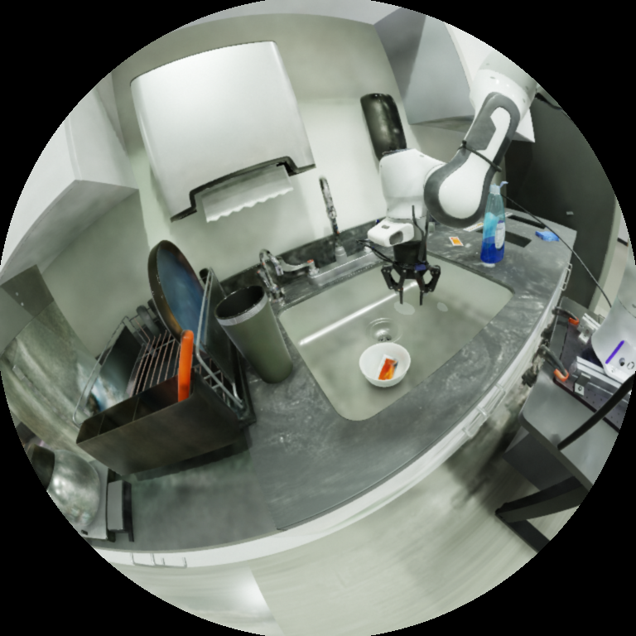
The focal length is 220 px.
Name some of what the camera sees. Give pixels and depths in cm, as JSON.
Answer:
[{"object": "cutlery holder", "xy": [151, 444], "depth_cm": 19.8}, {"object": "cup", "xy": [248, 312], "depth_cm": 29.1}, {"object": "dish rack", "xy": [113, 391], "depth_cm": 32.3}, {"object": "tap spout", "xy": [323, 183], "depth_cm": 44.0}, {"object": "white round dish", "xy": [391, 349], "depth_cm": 52.7}, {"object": "paper towel", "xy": [221, 206], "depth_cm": 40.1}]

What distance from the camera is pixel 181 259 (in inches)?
14.42

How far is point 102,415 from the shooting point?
200 millimetres

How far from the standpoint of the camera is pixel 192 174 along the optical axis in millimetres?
313

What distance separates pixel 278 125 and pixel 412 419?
1.899ft

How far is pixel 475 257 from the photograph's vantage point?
55.6 centimetres

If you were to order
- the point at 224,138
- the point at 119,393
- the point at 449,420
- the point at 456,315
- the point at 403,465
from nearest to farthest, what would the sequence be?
the point at 403,465
the point at 449,420
the point at 224,138
the point at 119,393
the point at 456,315

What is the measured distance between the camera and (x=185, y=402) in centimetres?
19.2

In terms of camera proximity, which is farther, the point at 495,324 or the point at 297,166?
the point at 297,166

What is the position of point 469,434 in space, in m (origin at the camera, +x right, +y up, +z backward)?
(0.332, -0.254, -0.359)

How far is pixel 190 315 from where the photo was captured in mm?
346

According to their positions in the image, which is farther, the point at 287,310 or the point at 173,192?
the point at 287,310

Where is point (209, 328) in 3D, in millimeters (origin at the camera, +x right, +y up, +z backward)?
(-169, -16, -319)

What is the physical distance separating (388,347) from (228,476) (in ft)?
1.455

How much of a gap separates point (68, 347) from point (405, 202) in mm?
793

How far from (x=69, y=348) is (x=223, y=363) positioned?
1.440ft

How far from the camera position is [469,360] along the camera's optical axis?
1.017ft

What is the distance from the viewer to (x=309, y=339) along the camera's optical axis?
26.59 inches
